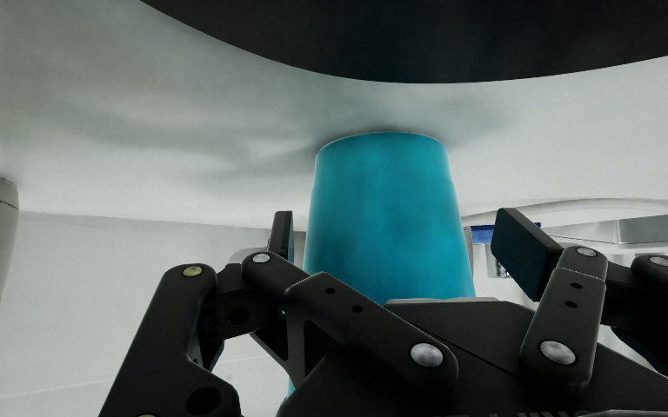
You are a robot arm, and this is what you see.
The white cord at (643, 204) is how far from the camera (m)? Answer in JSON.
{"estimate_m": 0.299}
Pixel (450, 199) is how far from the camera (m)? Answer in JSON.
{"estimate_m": 0.156}
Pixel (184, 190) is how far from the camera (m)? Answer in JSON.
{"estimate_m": 0.256}
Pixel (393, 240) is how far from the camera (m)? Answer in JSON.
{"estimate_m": 0.140}
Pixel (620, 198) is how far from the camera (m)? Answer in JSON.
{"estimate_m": 0.300}
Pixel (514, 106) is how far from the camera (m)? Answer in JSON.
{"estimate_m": 0.135}
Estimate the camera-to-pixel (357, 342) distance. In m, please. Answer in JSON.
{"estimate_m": 0.076}
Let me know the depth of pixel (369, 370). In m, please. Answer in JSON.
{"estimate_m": 0.075}
